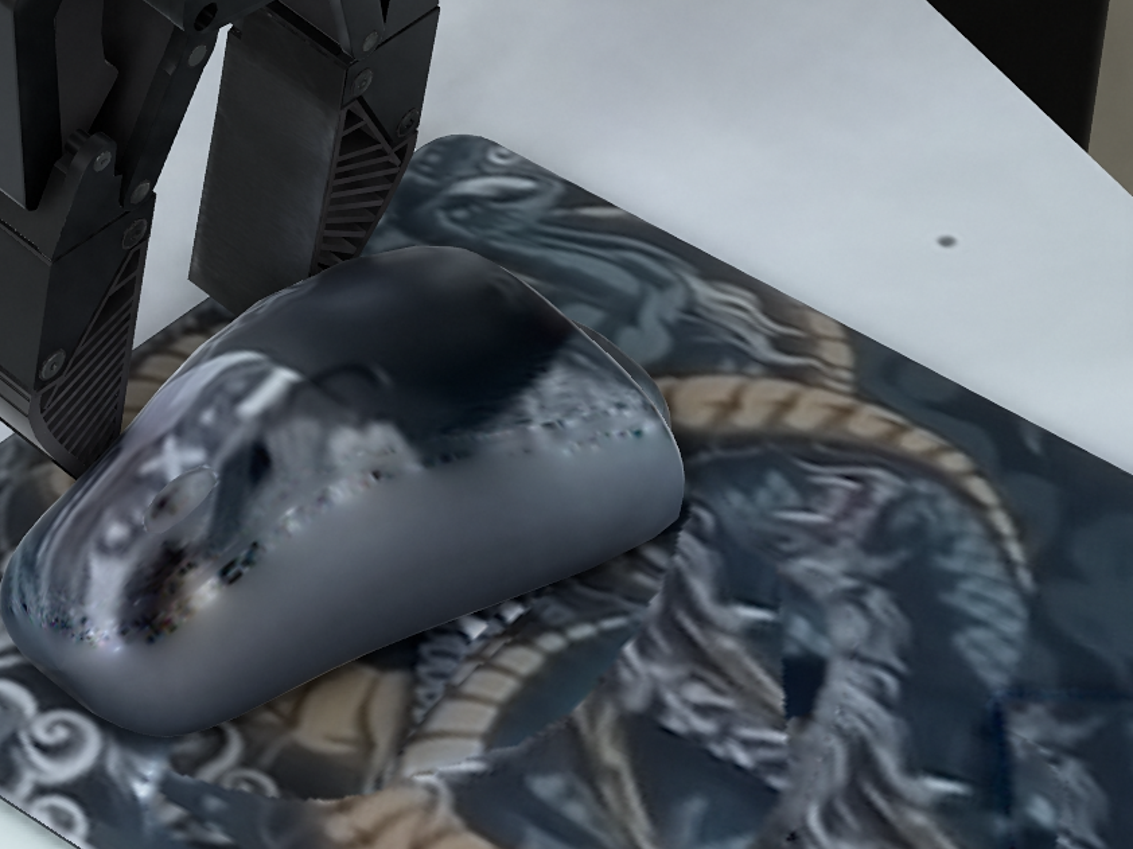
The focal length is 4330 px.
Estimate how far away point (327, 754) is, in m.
0.711
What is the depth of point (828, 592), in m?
0.742
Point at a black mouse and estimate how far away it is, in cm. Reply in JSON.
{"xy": [298, 498], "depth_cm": 71.1}
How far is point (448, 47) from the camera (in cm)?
86.4
